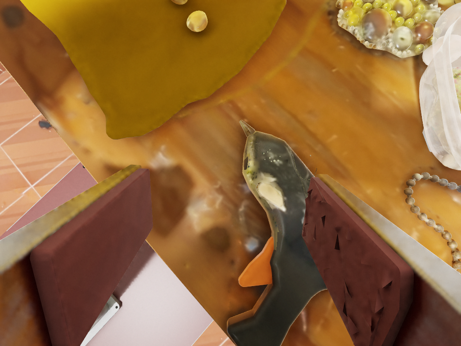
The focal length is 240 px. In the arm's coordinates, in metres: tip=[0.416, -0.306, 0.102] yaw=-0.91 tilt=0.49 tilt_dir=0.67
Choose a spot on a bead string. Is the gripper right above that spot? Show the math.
Bead string: at (458, 263)
Where the gripper would land: (228, 209)
Error right in the picture ≈ 0.157 m
Error up in the picture ≈ -0.028 m
Picture right, in the arm's axes = (cos(yaw), sin(yaw)) = (cos(-0.91), sin(-0.91)) = (0.614, -0.790)
Picture up, in the arm's axes = (-sin(yaw), cos(yaw)) = (0.790, 0.614)
Move = error right × picture right + error up × picture up = 0.157 × (0.614, -0.790) + (-0.028) × (0.790, 0.614) = (0.074, -0.141) m
New position = tip + move = (0.416, -0.306) + (0.074, -0.141) = (0.490, -0.447) m
Distance to move = √(0.074² + (-0.141)²) = 0.159 m
Lined up (within 0.02 m)? 0.159 ≥ 0.02, so no
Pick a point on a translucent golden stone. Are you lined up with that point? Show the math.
Translucent golden stone: at (197, 19)
Where the gripper would land: (228, 209)
Error right in the picture ≈ -0.029 m
Error up in the picture ≈ 0.140 m
Picture right, in the arm's axes = (cos(yaw), sin(yaw)) = (cos(-0.91), sin(-0.91)) = (0.614, -0.790)
Picture up, in the arm's axes = (-sin(yaw), cos(yaw)) = (0.790, 0.614)
Move = error right × picture right + error up × picture up = -0.029 × (0.614, -0.790) + 0.140 × (0.790, 0.614) = (0.093, 0.109) m
New position = tip + move = (0.416, -0.306) + (0.093, 0.109) = (0.509, -0.197) m
Distance to move = √(0.093² + 0.109²) = 0.143 m
Lined up (within 0.02 m)? 0.143 ≥ 0.02, so no
